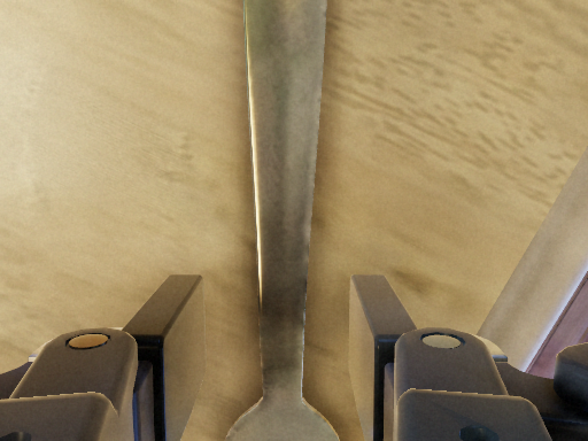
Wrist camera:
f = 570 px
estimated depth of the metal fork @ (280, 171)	116 mm
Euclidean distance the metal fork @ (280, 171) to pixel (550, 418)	68 mm
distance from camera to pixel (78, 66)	120 mm
